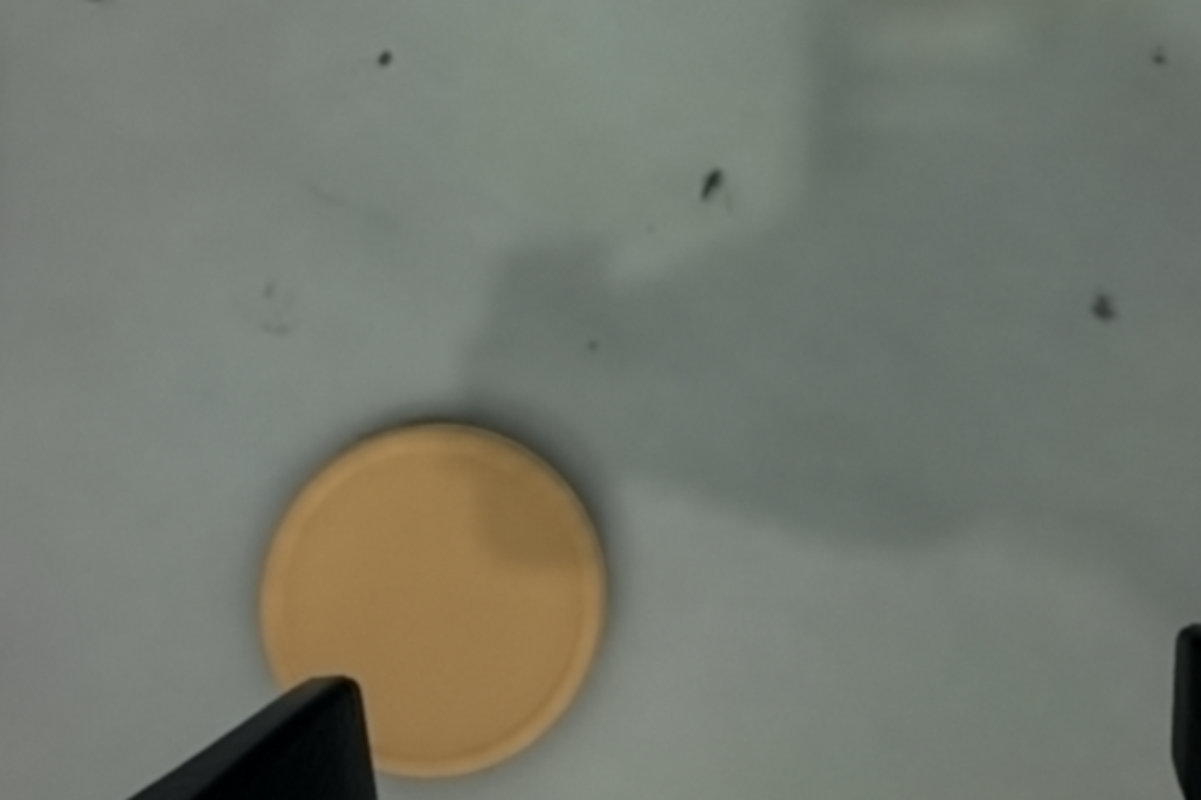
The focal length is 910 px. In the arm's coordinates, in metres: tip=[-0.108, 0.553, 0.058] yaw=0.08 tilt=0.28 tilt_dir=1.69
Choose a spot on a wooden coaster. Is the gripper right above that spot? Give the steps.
Wooden coaster: at (444, 595)
Where the gripper would land: (755, 570)
Gap right in the image ≈ -0.065 m
Gap up in the image ≈ -0.001 m
Image right, in the arm's axes = (cos(yaw), sin(yaw)) = (cos(0.08), sin(0.08)) = (0.997, 0.080)
Image up, in the arm's axes = (-sin(yaw), cos(yaw)) = (-0.080, 0.997)
Move = gap right · image right + gap up · image up = -0.065 · (0.997, 0.080) + (-0.001) · (-0.080, 0.997) = (-0.065, -0.006) m
Target = tip + move = (-0.108, 0.553) + (-0.065, -0.006) = (-0.173, 0.547) m
Distance to move = √((-0.065)² + (-0.006)²) = 0.065 m
Lined up (within 0.02 m)? 0.065 ≥ 0.02, so no
